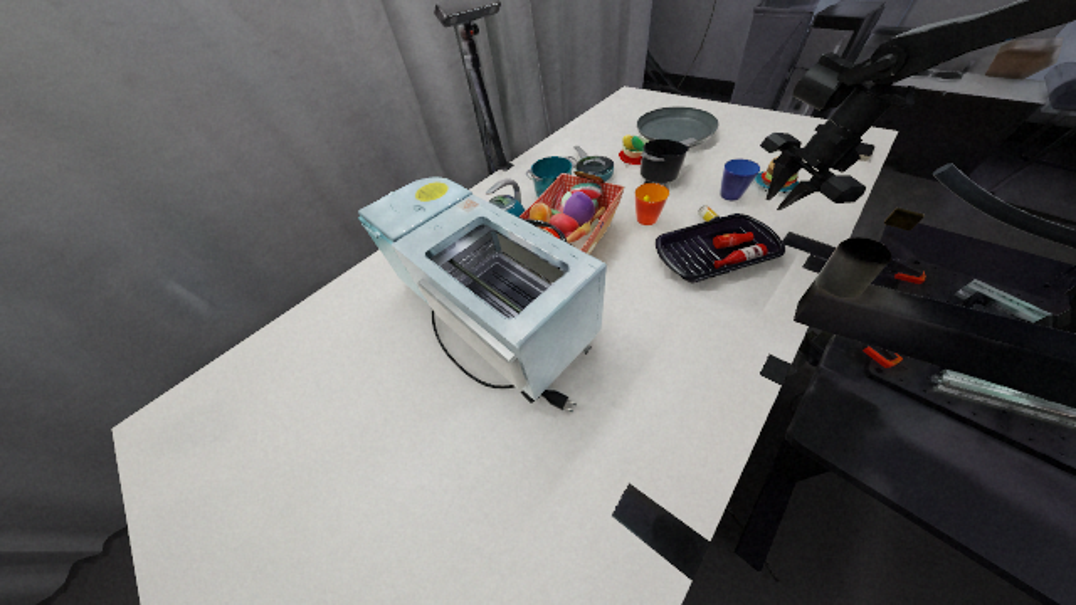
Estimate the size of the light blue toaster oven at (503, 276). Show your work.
True size ≈ 47.2 cm
Opposite edges: (400, 188), (586, 347)
Size in pixels = √((586 - 400)² + (347 - 188)²) = 245 px
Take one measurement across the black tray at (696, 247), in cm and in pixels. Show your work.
True size ≈ 25.8 cm
Opposite edges: (664, 262), (773, 231)
Size in pixels = √((773 - 664)² + (262 - 231)²) = 113 px
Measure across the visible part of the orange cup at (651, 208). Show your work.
True size ≈ 10.1 cm
Opposite edges: (651, 183), (651, 224)
Size in pixels = 224 - 183 = 41 px
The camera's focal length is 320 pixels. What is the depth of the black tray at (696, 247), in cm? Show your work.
Depth = focal length × true size / size in pixels = 320 × 25.8 / 113 = 73.1 cm
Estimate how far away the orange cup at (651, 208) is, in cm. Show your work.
Depth = focal length × true size / size in pixels = 320 × 10.1 / 41 = 78.8 cm
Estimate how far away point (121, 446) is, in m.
0.58
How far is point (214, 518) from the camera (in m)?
0.49
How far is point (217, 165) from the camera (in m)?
0.87
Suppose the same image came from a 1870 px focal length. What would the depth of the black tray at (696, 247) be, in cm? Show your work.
Depth = focal length × true size / size in pixels = 1870 × 25.8 / 113 = 427.0 cm
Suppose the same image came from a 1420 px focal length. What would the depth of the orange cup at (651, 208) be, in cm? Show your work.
Depth = focal length × true size / size in pixels = 1420 × 10.1 / 41 = 349.8 cm
